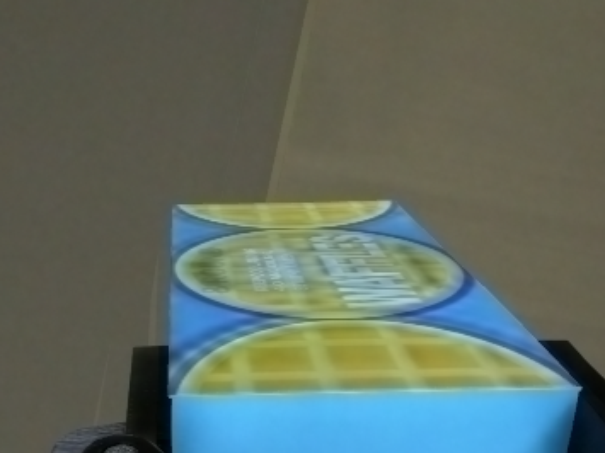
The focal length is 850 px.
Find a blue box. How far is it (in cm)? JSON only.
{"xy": [326, 314], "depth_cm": 17.0}
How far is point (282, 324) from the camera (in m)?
0.17
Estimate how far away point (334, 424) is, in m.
0.14
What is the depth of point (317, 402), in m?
0.14
